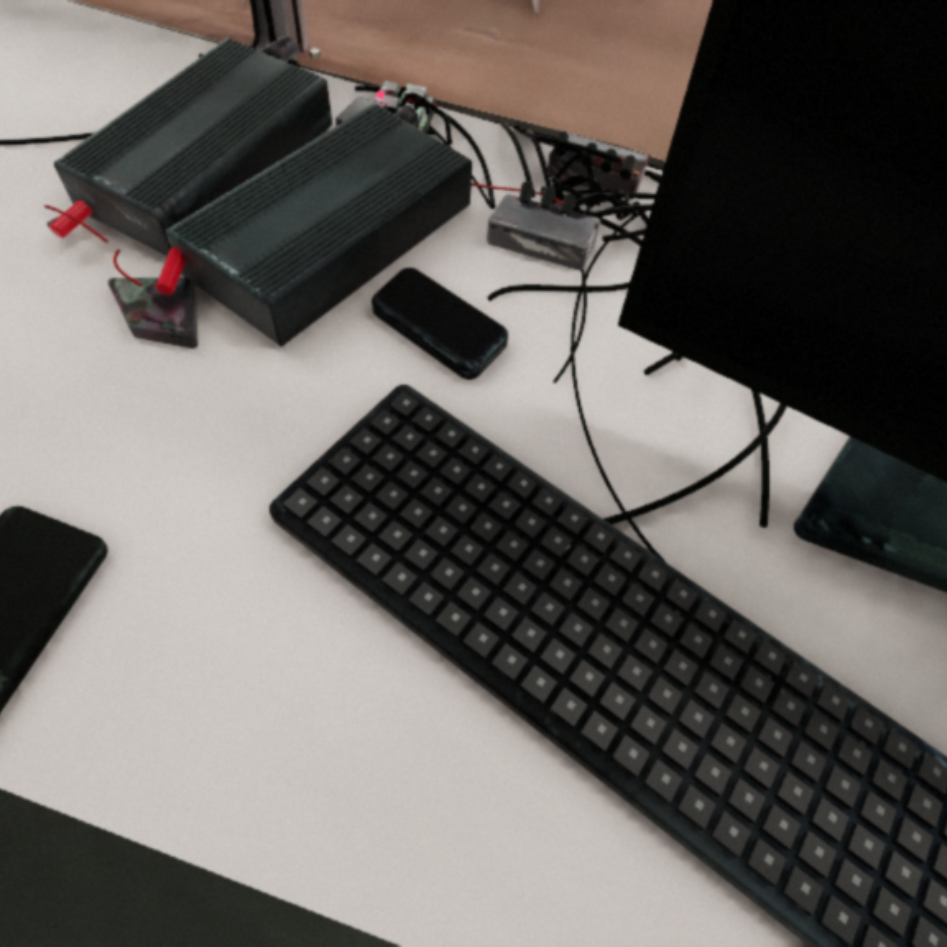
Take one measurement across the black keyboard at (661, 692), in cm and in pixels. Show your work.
Actual size ≈ 13.5 cm
Edges: (601, 780), (723, 603)
Size in the image = sqrt((723 - 601)^2 + (780 - 603)^2) = 215 px
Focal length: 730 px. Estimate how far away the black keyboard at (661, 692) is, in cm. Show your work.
Depth = focal length * actual size / size in the image = 730 * 13.5 / 215 = 45.8 cm
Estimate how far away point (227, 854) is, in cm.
39.0
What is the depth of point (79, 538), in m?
0.47
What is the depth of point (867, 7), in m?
0.29
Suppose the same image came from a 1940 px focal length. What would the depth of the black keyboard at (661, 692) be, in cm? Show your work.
Depth = focal length * actual size / size in the image = 1940 * 13.5 / 215 = 121.8 cm
